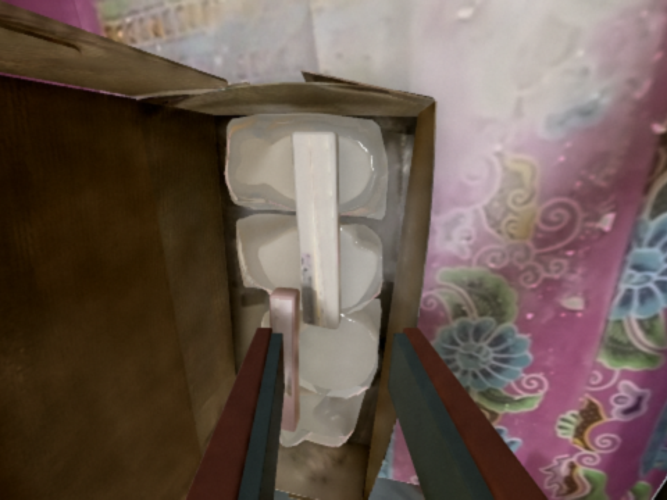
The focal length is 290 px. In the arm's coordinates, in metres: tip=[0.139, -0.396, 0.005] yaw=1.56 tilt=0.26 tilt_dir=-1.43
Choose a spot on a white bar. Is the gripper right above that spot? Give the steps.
White bar: pixel (321, 245)
Going straight down, the gripper lands at: (360, 266)
Gap right in the image ≈ -0.018 m
Gap up in the image ≈ 0.013 m
Image right, in the arm's axes = (cos(yaw), sin(yaw)) = (cos(1.56), sin(1.56)) = (0.011, 1.000)
Image up, in the arm's axes = (-sin(yaw), cos(yaw)) = (-1.000, 0.011)
Move = gap right * image right + gap up * image up = -0.018 * (0.011, 1.000) + 0.013 * (-1.000, 0.011) = (-0.013, -0.018) m
Target = tip + move = (0.139, -0.396) + (-0.013, -0.018) = (0.126, -0.414) m
Distance to move = sqrt((-0.013)^2 + (-0.018)^2) = 0.022 m
Lined up (within 0.02 m)? 0.022 >= 0.02, so no
